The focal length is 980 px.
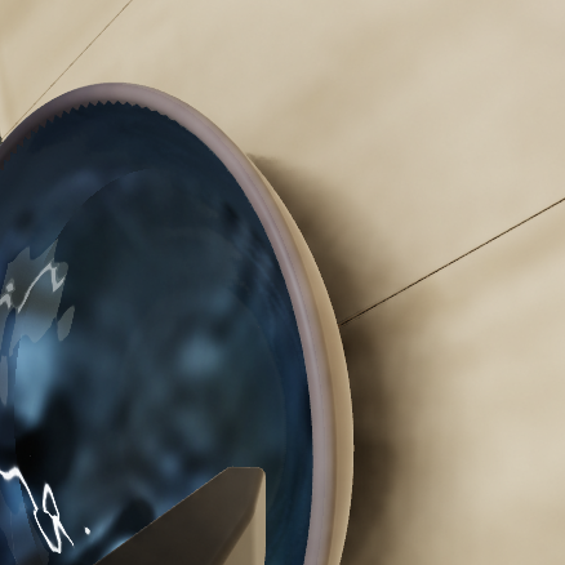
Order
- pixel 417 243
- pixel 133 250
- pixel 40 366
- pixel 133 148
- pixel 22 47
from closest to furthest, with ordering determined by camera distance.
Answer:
pixel 417 243 → pixel 133 148 → pixel 133 250 → pixel 40 366 → pixel 22 47

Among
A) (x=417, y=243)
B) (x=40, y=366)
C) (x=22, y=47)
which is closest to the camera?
(x=417, y=243)

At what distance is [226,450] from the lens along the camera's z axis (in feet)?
1.02

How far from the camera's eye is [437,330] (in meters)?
0.26

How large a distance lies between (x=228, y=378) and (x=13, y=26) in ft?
0.68

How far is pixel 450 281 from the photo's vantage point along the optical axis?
0.26 m

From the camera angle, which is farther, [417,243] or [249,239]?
[249,239]

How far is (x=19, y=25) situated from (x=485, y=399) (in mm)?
277

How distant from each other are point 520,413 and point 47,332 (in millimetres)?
190

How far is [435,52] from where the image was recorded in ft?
0.87

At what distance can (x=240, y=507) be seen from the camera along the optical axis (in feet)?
0.30

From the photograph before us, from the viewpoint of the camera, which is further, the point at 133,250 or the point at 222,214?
the point at 133,250

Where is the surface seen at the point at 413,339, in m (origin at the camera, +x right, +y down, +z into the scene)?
(0.036, 0.016, 0.268)

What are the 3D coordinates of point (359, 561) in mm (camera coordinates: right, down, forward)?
(22, 80, 280)

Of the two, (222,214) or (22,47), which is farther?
(22,47)

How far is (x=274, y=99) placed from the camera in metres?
0.31

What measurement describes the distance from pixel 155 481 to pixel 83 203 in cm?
9.8

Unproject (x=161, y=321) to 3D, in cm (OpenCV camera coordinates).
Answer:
(-4.1, 1.3, 33.7)

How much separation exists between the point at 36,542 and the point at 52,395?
5.3cm

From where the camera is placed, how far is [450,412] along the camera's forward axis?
25.8 centimetres

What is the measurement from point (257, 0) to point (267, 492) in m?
0.16

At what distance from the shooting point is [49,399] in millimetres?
367

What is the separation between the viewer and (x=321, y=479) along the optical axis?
0.22m
